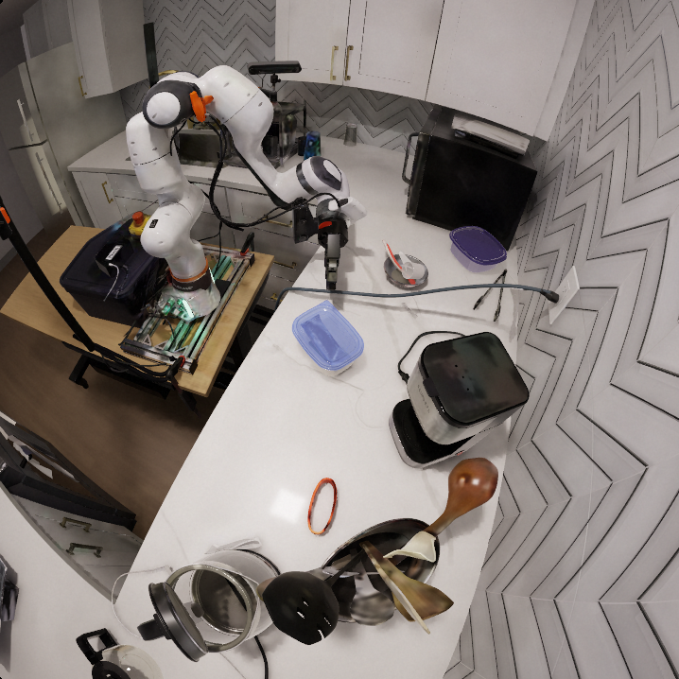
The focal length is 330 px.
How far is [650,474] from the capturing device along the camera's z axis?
22.7 cm

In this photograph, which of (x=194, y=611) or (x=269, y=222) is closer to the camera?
(x=194, y=611)

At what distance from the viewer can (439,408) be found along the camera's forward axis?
43.6cm

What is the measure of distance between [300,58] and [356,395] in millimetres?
1283

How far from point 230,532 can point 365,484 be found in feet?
0.915

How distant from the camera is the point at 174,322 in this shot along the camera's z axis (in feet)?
3.354

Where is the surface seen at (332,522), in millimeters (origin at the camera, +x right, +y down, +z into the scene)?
(-15, 342, 559)

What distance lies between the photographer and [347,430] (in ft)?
2.196

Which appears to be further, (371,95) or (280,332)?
(371,95)

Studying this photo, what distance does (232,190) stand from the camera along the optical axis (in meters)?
1.275

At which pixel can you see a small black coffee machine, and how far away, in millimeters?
(480, 374), 464 millimeters

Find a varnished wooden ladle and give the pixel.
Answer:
(465, 477)

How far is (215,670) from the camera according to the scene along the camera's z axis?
361mm

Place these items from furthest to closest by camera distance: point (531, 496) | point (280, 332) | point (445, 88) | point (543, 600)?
point (445, 88)
point (280, 332)
point (531, 496)
point (543, 600)

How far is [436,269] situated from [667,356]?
75.9 centimetres

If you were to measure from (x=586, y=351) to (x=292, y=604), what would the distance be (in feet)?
1.838

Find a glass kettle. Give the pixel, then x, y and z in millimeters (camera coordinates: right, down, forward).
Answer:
(225,609), at (-186, 431, 389)

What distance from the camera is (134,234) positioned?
3.069 ft

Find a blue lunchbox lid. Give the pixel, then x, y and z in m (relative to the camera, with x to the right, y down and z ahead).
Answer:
(333, 345), at (-0.013, 0.013, 0.703)

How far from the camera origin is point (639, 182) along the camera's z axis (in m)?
0.352

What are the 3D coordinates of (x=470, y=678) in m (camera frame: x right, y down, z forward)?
(0.207, 0.549, 0.306)

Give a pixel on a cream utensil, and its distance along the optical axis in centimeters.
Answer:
[426,542], 40.8 centimeters
